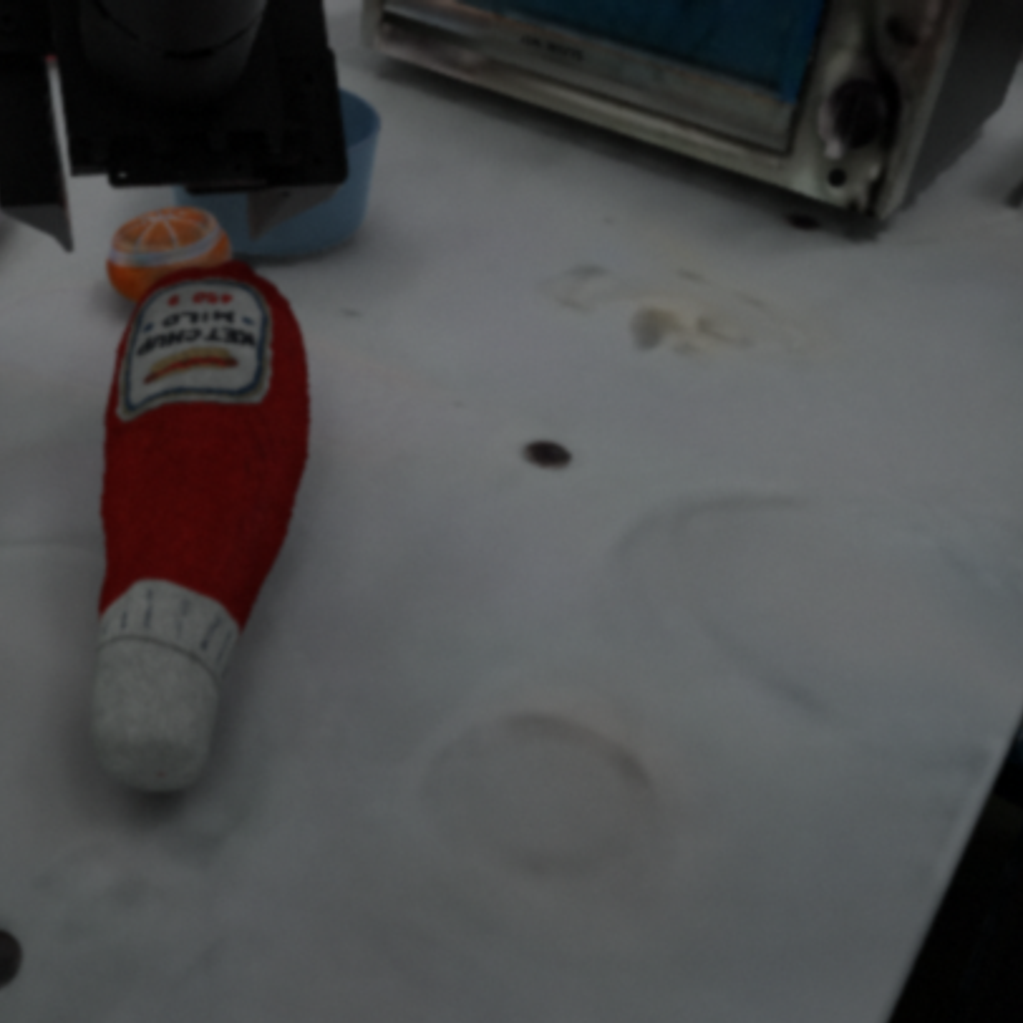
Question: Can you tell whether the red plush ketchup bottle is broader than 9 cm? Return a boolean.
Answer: false

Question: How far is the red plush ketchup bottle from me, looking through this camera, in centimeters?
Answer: 38.1 cm

